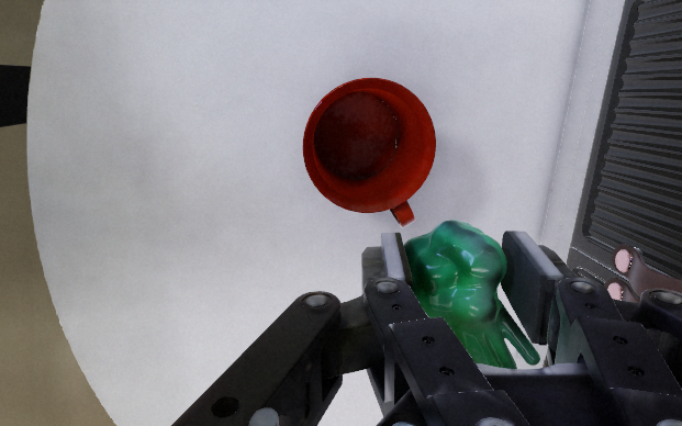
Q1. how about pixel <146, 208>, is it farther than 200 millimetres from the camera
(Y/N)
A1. Y

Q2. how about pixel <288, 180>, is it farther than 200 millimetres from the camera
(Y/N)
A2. Y

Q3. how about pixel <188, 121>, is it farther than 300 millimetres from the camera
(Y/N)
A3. Y

